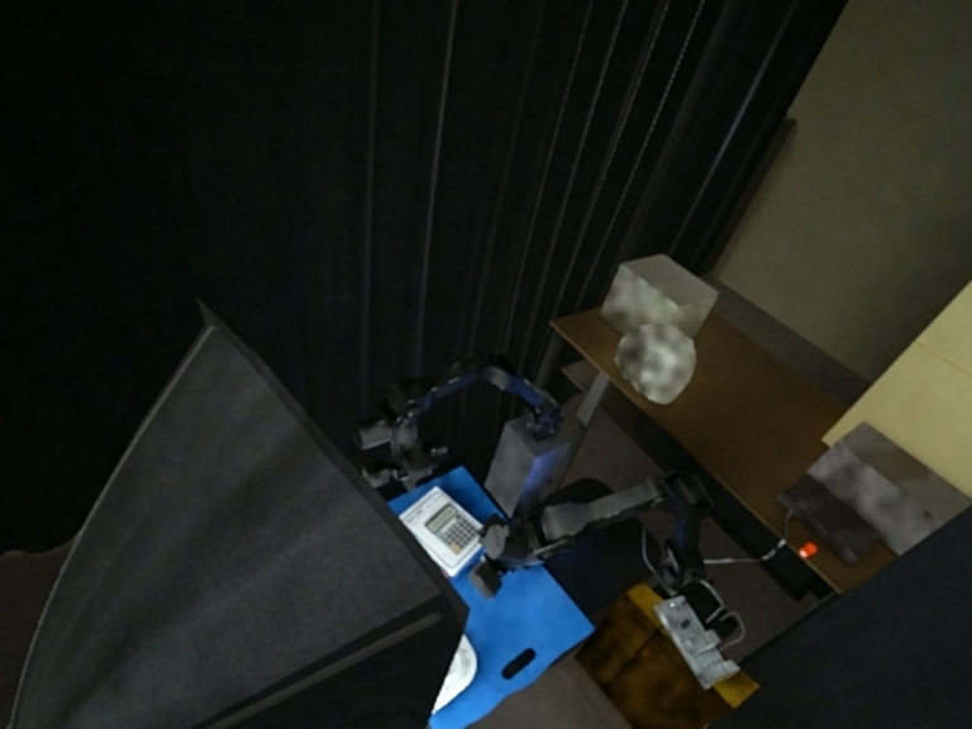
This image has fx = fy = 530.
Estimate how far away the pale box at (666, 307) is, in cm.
195.1
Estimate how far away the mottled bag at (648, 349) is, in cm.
169.5
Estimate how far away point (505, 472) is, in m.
1.593
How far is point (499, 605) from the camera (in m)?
1.116
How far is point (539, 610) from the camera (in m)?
1.125
